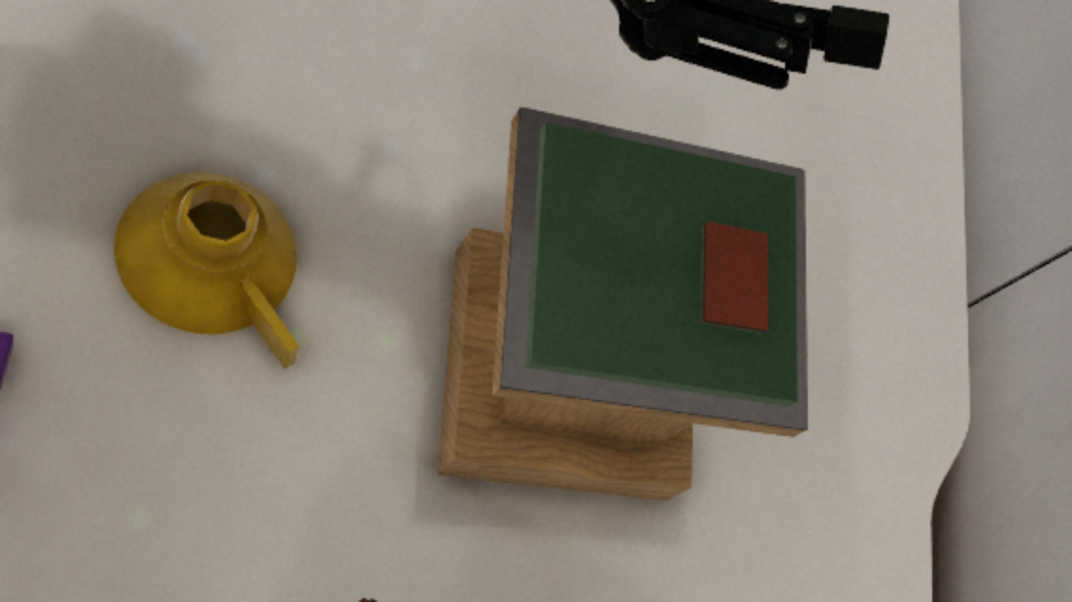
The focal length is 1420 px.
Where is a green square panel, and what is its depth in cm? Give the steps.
Pixel: (667, 302)
Edge pixels: (532, 244), (796, 283)
Size in the image = sqrt((796 - 532)**2 + (283 - 244)**2) = 267 px
Real size ~ 10.5 cm
Distance from the camera = focal length * real size / size in the image = 1420 * 10.5 / 267 = 55.8 cm
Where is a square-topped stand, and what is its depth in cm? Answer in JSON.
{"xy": [518, 410], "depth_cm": 58.8}
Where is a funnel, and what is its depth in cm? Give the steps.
Pixel: (208, 272)
Edge pixels: (119, 222), (292, 284)
Size in the image = sqrt((292 - 119)**2 + (284 - 222)**2) = 184 px
Real size ~ 7.3 cm
Distance from the camera = focal length * real size / size in the image = 1420 * 7.3 / 184 = 56.3 cm
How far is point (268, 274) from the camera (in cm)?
60.0
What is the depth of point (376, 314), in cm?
63.0
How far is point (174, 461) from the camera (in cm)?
57.4
